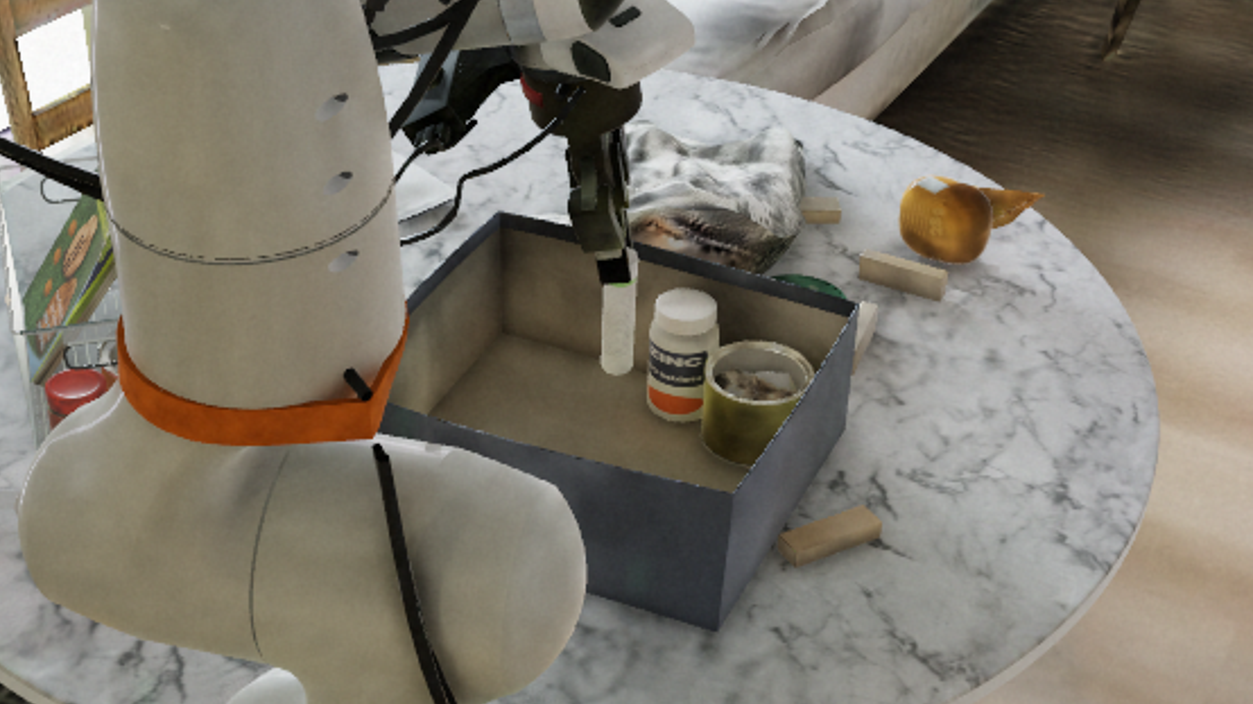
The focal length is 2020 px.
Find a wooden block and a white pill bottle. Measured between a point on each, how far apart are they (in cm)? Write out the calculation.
Wooden block: at (815, 537), depth ≈ 145.3 cm
White pill bottle: at (681, 388), depth ≈ 156.1 cm
Offset in the image plane ≈ 14.6 cm
Depth offset = 156.1 - 145.3 = 10.8 cm
Straight-line distance = sqrt(offset in the image plane^2 + depth offset^2) = sqrt(14.6^2 + 10.8^2) = 18.2 cm
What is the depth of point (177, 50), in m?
0.691
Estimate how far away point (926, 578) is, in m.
1.445
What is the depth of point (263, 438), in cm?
78.9
